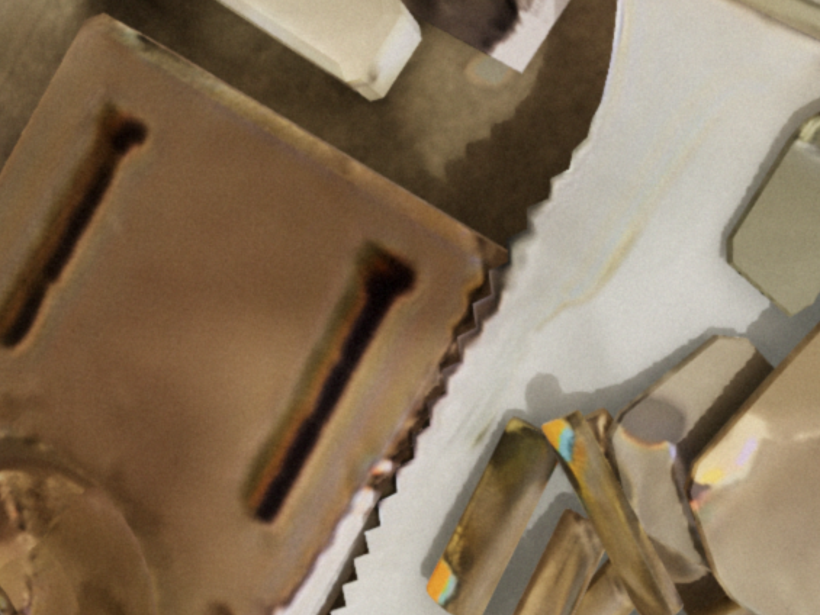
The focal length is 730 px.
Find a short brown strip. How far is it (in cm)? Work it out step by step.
Location: (488, 559)
Endpoints: (466, 506), (522, 534)
Size in the image = √((522 - 466)² + (534 - 506)²) = 63 px
Real size ≈ 2.1 cm
Depth = focal length × real size / size in the image = 730 × 2.1 / 63 = 24.3 cm
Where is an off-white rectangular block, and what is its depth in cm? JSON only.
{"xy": [365, 26], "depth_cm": 25.7}
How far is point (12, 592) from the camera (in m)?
0.219
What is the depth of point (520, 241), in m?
0.224
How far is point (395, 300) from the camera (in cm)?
23.0
